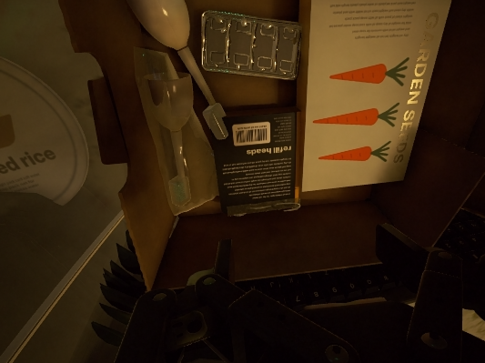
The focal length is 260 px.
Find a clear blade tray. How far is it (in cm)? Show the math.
Pixel: (267, 45)
Opposite edges: (201, 40), (301, 51)
Apparent size = sqrt((301 - 201)^2 + (51 - 40)^2) = 101 px
Actual size: about 8.1 cm
Depth = focal length * actual size / apparent size = 260 * 8.1 / 101 = 20.9 cm
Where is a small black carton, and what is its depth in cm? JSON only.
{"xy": [253, 140], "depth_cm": 24.2}
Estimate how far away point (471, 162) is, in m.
0.21
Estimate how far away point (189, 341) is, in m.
0.10
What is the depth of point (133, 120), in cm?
18.9
